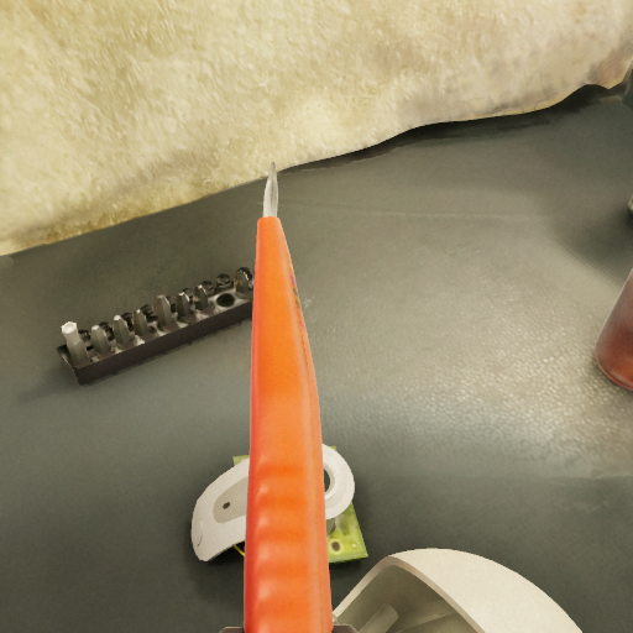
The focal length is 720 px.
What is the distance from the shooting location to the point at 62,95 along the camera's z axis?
30.6cm

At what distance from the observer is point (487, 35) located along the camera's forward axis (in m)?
0.326

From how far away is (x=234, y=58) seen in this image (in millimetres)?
334

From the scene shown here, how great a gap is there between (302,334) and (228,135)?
0.254m

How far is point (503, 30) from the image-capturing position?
32.4 centimetres

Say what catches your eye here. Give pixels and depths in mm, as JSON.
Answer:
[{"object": "black screwdriver bit strip", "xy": [219, 305], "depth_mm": 284}]

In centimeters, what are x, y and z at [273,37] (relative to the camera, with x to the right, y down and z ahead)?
(-2.0, -12.9, 33.4)

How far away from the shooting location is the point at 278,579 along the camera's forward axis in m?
0.096

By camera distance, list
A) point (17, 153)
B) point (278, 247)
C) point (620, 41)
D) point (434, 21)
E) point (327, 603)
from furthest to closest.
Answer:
1. point (620, 41)
2. point (434, 21)
3. point (17, 153)
4. point (278, 247)
5. point (327, 603)

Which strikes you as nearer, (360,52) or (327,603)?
(327,603)

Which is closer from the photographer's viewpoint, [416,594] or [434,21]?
[416,594]

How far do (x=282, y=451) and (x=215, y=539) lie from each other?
0.119 m

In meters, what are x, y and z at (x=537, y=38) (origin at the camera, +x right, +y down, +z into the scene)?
(0.101, -0.127, 0.330)

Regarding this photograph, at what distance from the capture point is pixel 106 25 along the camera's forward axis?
297 mm

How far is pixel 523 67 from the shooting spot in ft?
1.127

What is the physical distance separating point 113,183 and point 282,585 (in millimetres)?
286

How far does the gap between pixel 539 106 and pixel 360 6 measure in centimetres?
11.3

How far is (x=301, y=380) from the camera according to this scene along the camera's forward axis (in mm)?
120
